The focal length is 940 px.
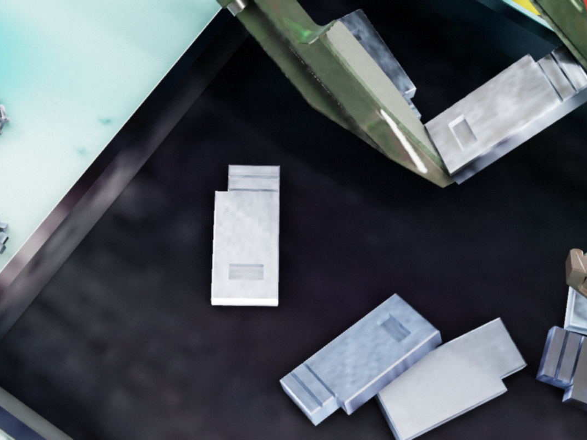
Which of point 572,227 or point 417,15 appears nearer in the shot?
point 572,227

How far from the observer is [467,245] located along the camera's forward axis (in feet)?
0.918

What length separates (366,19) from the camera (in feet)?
0.980

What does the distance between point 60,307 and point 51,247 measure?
17 mm

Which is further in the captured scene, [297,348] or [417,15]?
[417,15]

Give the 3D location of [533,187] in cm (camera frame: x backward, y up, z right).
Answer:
(-28.7, 1.0, 7.3)

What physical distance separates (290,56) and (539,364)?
0.112m

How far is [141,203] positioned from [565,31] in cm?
12.9

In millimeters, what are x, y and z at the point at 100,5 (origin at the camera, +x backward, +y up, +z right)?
(-309, 70, -63)

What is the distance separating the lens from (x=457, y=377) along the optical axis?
0.849 ft

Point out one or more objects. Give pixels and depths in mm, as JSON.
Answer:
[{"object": "rectangular housing", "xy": [353, 374], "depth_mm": 253}]

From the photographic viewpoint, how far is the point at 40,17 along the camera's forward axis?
307 mm

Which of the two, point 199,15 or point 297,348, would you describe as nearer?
point 297,348

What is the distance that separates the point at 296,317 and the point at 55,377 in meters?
0.069

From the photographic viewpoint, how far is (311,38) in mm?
239

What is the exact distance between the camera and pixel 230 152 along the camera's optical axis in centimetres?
28.7

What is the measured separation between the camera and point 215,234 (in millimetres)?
271

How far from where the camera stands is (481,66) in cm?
30.2
